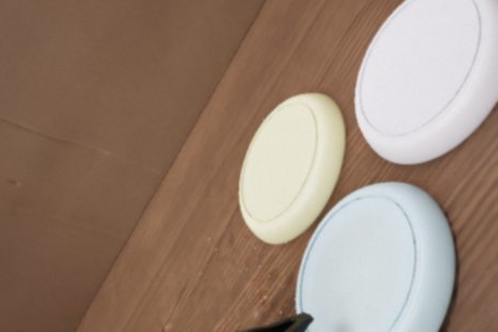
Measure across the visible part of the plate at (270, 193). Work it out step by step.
Real size: about 17.7 cm
Edge pixels: (257, 236), (327, 96)
Size in pixels = sqrt((327 - 257)^2 + (236 - 96)^2) = 157 px
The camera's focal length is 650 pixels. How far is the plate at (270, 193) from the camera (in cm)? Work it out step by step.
Depth = focal length * real size / size in pixels = 650 * 17.7 / 157 = 73.3 cm
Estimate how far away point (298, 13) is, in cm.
86.8
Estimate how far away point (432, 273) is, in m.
0.50
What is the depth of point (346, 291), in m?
0.57
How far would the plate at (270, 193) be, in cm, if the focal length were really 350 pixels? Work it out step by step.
Depth = focal length * real size / size in pixels = 350 * 17.7 / 157 = 39.5 cm
